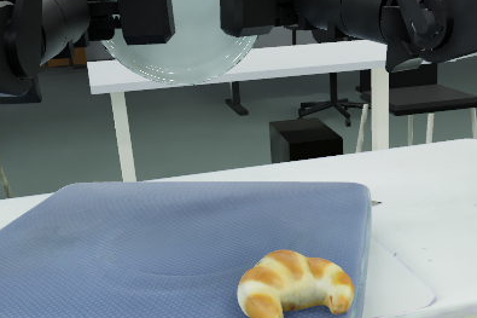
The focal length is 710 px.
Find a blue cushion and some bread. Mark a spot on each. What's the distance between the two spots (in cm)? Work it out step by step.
Blue cushion: at (174, 285), depth ≈ 65.7 cm
Bread: at (294, 272), depth ≈ 59.8 cm
Offset across the image ≈ 11.2 cm
Depth offset = 65.7 − 59.8 = 5.9 cm
Distance = √(offset across the image² + depth offset²) = √(11.2² + 5.9²) = 12.7 cm
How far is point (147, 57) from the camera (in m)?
0.707
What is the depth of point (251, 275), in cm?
60.2
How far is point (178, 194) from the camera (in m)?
0.916
